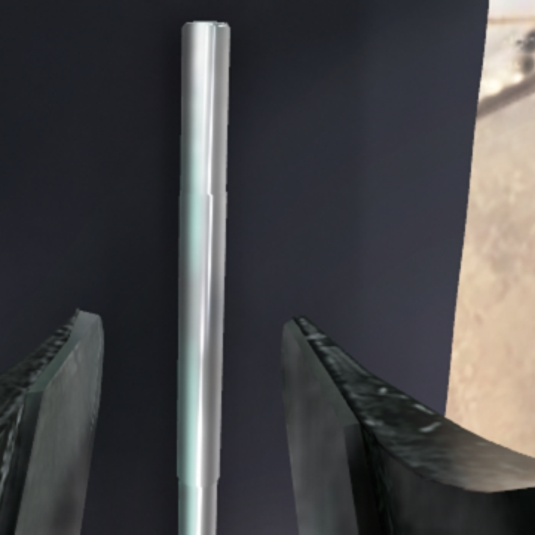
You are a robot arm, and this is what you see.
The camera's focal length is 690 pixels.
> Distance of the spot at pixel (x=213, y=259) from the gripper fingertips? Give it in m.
Distance is 0.014 metres.
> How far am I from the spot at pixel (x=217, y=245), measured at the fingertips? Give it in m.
I estimate 0.016 metres.
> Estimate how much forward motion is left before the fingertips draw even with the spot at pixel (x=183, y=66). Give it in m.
Estimated 0.039 metres.
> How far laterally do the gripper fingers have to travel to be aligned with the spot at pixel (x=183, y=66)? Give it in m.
Just about 0.002 metres left.
